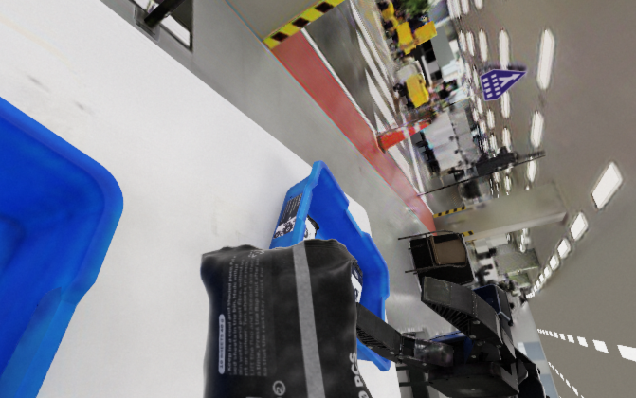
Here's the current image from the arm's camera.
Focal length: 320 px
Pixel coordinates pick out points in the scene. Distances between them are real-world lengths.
Prompt: Distance from point (161, 258) to point (32, 101)? A rough figure will do. Reply in plain English.
Response: Straight-line distance, point (32, 101) to point (161, 258): 0.16 meters.

Prompt: Distance from point (106, 34) to point (81, 218)? A rough figure will do. Reply in plain English.
Response: Straight-line distance, point (81, 218) to point (106, 34): 0.24 meters.

Prompt: Distance from point (372, 267) to point (31, 219)? A rough figure will do. Reply in plain English.
Response: Straight-line distance, point (31, 219) to point (372, 267): 0.59 meters.

Prompt: In this picture, how far from the camera is point (31, 219)? A rough figure will do. Reply in plain English.
Response: From the viewpoint of this photo, point (31, 219) is 0.21 meters away.

Prompt: Tell me the distance from the viewpoint to point (372, 267). A rough figure will do. Reply in plain English.
Response: The distance from the camera to point (372, 267) is 0.70 meters.

Prompt: What depth would a depth sensor at the camera report for point (81, 218)? A rough figure will do. Reply in plain English.
Response: Point (81, 218) lies at roughly 0.20 meters from the camera.

Prompt: Estimate how far from the lens point (106, 34) is. A rough figure will do. Reply in plain English.
Response: The distance from the camera to point (106, 34) is 0.34 meters.

